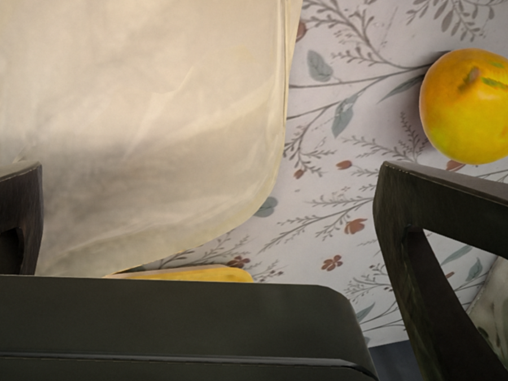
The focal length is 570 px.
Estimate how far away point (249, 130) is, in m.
0.28
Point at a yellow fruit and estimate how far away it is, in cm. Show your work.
Pixel: (481, 114)
Opposite edges: (476, 47), (476, 165)
Apparent span = 165 − 47 = 118 px
Physical span ≈ 5.6 cm
Depth = focal length × physical span ÷ apparent span = 570 × 5.6 ÷ 118 = 27.1 cm
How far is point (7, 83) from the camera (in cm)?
18.9
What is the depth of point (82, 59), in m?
0.20
